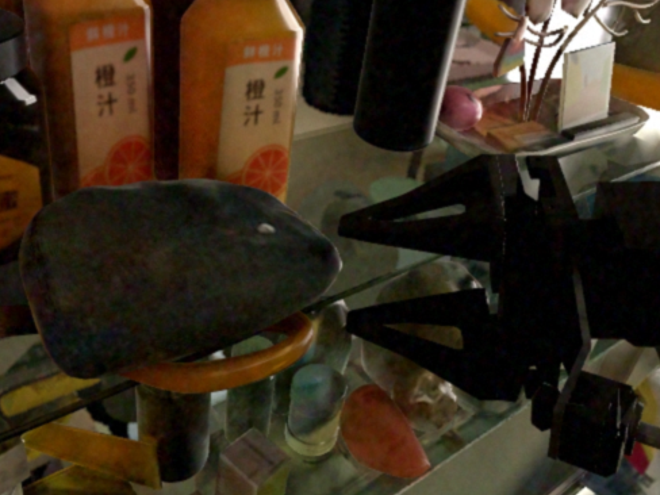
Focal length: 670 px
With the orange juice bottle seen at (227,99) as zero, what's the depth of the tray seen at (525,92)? Approx. 21.2 cm.
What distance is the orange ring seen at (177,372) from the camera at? Approx. 29.5 cm.
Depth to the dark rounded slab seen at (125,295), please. Approx. 28.7 cm.
